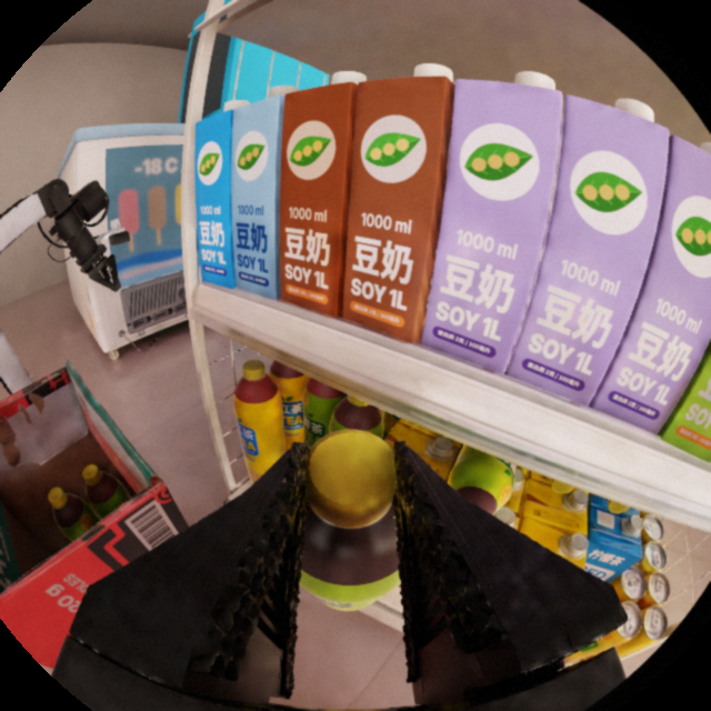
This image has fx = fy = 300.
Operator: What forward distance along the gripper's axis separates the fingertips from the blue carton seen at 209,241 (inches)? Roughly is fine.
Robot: That'd be 9 inches.
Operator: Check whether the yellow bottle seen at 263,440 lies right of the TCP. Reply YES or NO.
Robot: NO
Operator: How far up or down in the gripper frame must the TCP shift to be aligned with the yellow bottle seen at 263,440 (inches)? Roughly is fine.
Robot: Go 9 inches down.
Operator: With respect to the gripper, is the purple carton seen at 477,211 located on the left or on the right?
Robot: Right, judging by the image.
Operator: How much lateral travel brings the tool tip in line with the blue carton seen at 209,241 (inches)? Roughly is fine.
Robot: Best guess: 6 inches left.
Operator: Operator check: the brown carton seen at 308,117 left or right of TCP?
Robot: Looks like left.
